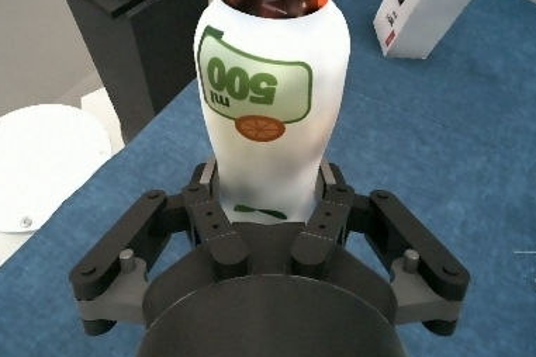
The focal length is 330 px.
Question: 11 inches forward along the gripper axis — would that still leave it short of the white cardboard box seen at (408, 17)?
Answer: no

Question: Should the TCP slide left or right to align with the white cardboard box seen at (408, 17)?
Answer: right

